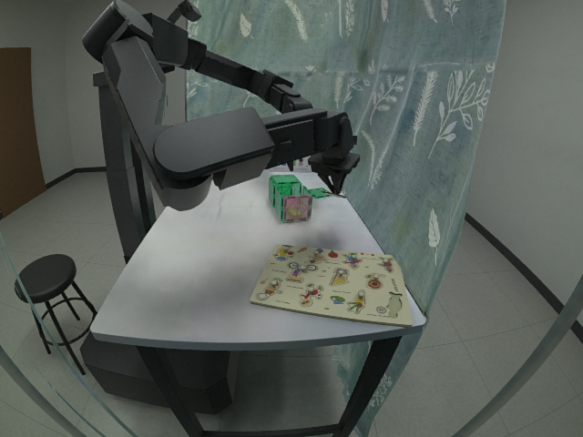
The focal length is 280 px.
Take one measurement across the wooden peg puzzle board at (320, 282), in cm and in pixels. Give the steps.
Real span ≈ 29.1 cm
Edges: (260, 276), (406, 292)
Span in pixels = √((406 - 260)² + (292 - 276)²) = 147 px
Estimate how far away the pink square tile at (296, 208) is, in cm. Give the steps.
Real span ≈ 7.5 cm
Edges: (283, 208), (310, 208)
Span in pixels = 310 - 283 = 27 px
Depth = focal length · real span / span in pixels = 280 · 7.5 / 27 = 77.8 cm
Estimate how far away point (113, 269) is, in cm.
165.0
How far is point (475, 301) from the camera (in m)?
1.505
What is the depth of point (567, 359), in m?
0.944
